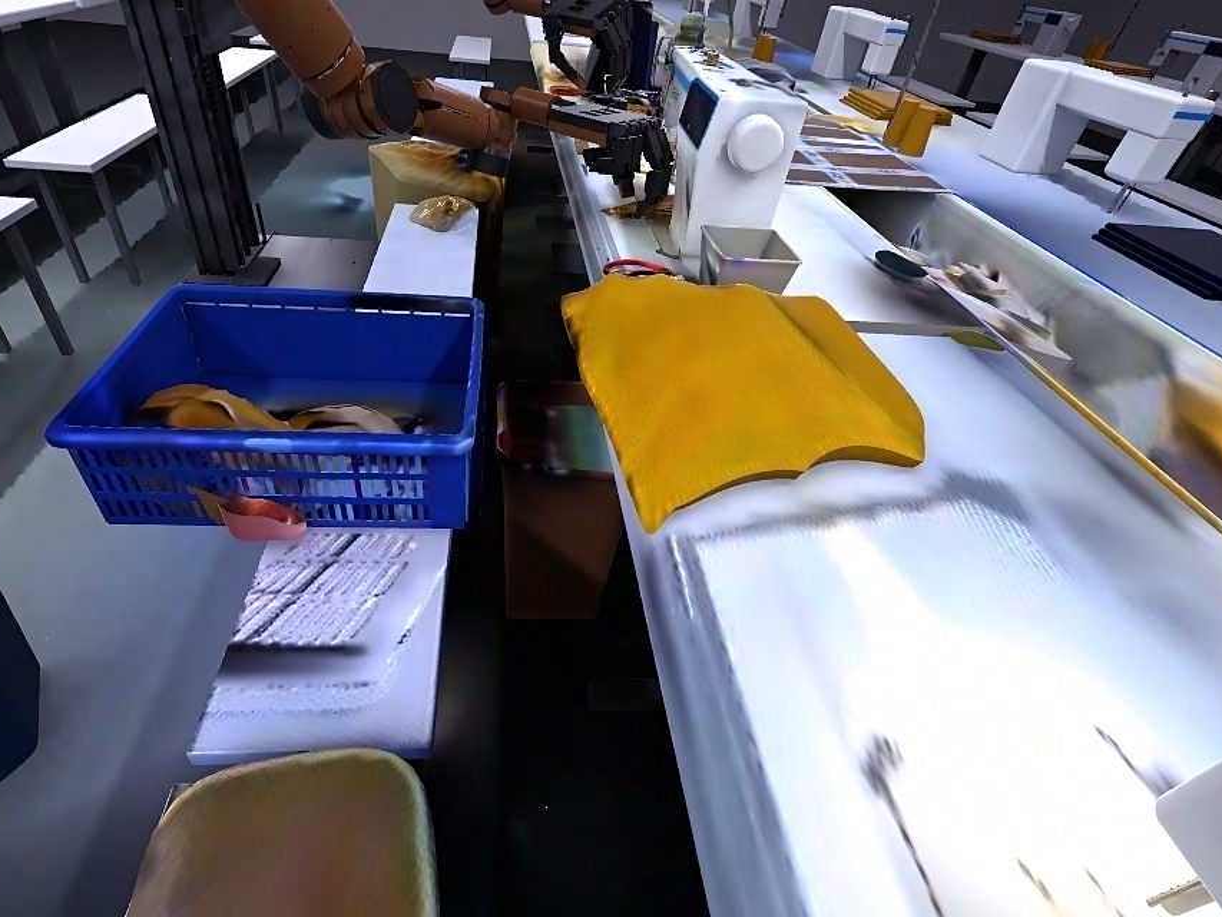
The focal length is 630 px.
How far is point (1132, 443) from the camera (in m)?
0.98
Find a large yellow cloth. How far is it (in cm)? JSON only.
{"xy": [698, 381], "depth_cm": 68.7}
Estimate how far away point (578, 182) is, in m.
1.29
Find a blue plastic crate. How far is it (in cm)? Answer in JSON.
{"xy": [437, 423], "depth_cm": 112.8}
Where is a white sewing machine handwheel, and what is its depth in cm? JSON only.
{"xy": [758, 139], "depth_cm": 87.2}
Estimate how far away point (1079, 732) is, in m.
0.44
